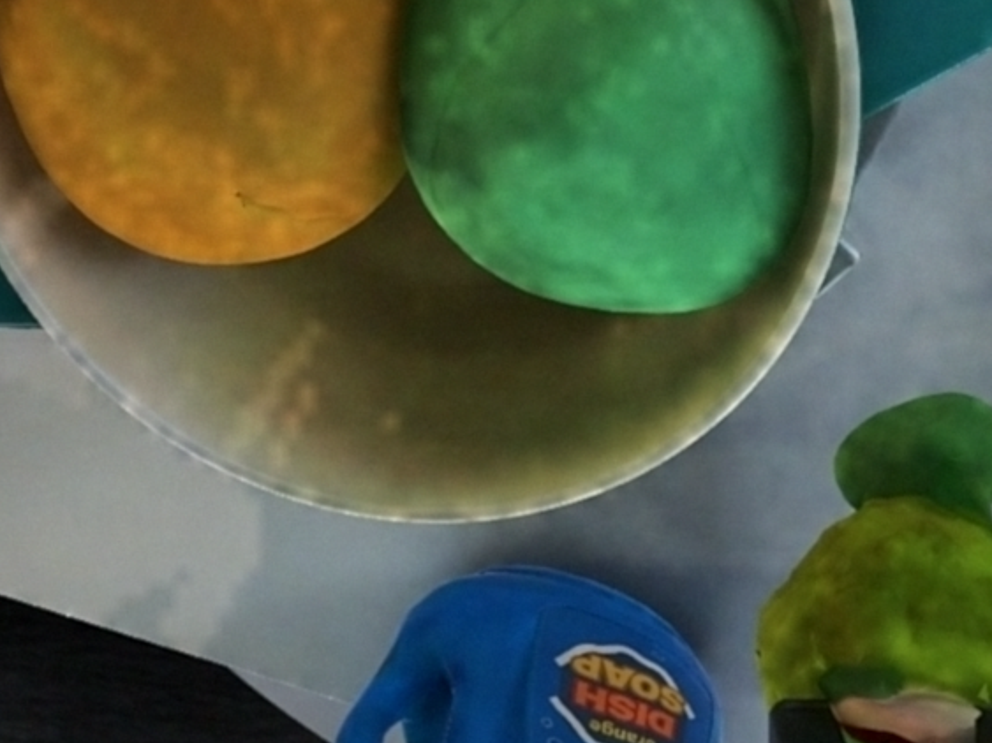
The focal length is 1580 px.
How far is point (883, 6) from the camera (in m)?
0.20
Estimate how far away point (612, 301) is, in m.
0.23
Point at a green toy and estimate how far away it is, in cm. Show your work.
Position in the image: (566, 50)
Edges: (399, 100), (810, 100)
Size in pixels = 810 − 399 = 411 px
Real size ≈ 5.5 cm
Distance from the camera = focal length × real size ÷ size in pixels = 1580 × 5.5 ÷ 411 = 21.1 cm
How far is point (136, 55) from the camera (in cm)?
19.9
